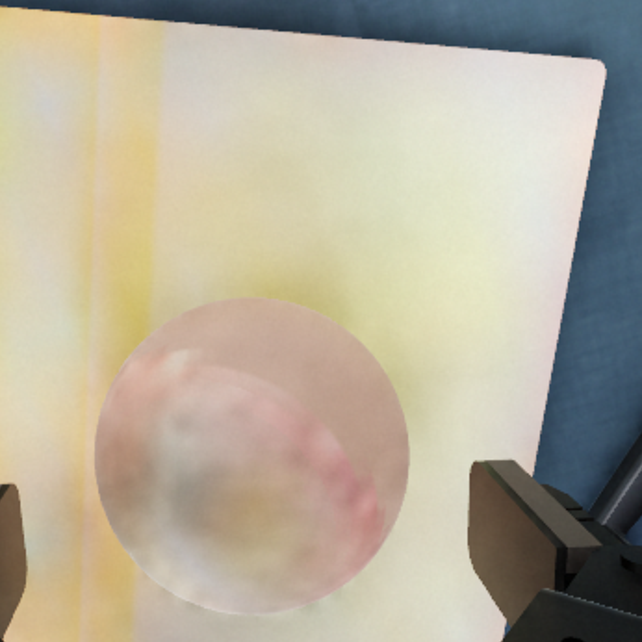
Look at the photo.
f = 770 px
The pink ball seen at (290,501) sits 12.6cm from the camera.
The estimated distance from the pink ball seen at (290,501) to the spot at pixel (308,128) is 8.8cm.
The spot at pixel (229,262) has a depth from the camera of 17.8cm.
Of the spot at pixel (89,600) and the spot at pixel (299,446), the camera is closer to the spot at pixel (299,446).
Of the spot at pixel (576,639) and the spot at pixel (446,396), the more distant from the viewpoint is the spot at pixel (446,396).
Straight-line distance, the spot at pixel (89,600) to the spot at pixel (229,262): 9.4cm.
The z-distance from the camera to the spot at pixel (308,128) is 17.5cm.
